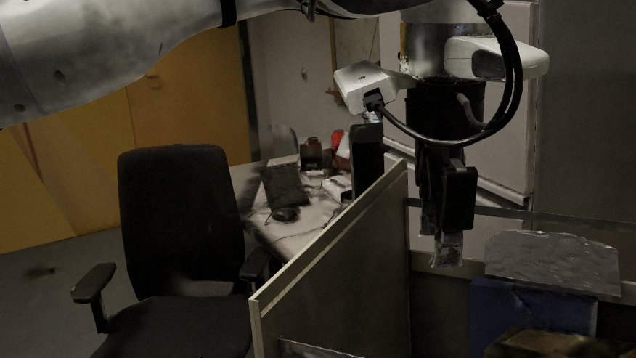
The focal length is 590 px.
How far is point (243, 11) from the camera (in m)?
0.54
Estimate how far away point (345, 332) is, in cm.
61.0
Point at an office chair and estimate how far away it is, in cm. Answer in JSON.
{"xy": [167, 245], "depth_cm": 203.4}
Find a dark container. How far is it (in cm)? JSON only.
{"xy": [311, 161], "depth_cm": 248.3}
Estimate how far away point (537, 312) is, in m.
0.70
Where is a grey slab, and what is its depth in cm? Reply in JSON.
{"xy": [561, 263], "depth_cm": 69.8}
